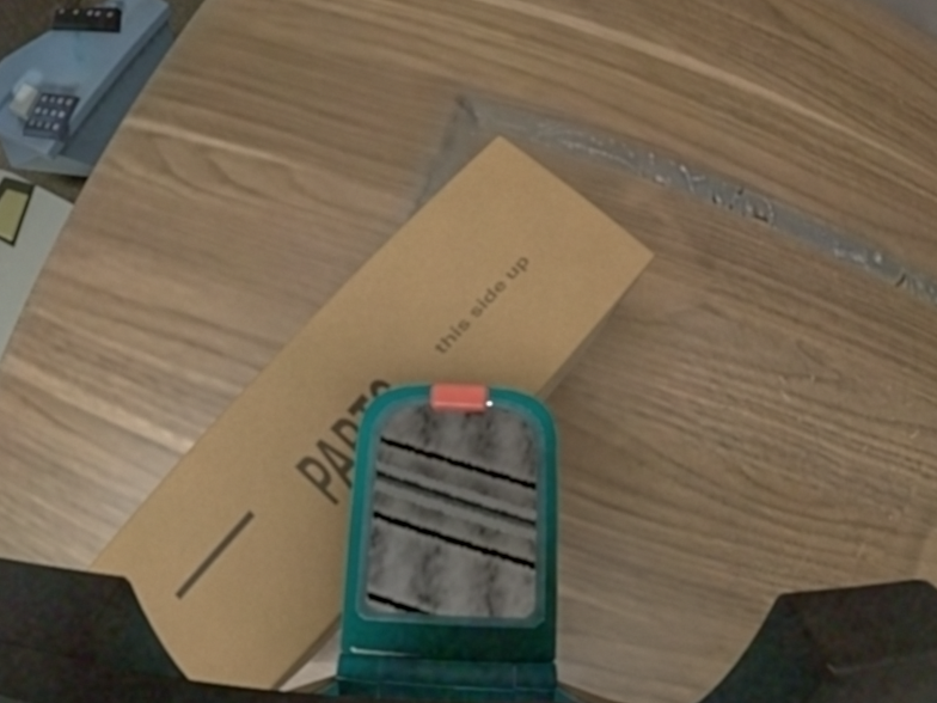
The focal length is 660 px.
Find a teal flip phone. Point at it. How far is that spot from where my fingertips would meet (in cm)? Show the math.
Where the fingertips would meet: pixel (441, 692), depth ≈ 15.2 cm
Teal flip phone: pixel (416, 548), depth ≈ 15.2 cm
Ahead = object depth - fingertip depth = 15.2 - 15.2 = 0.0 cm
Right of the fingertips ≈ -0.6 cm
Down from the fingertips ≈ -3.8 cm
Straight-line distance = √(ahead² + right² + down²) = √(0.0² + (-0.6)² + (-3.8)²) = 3.8 cm
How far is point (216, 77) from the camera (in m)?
0.376
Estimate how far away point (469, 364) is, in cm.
19.0
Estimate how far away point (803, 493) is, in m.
0.322
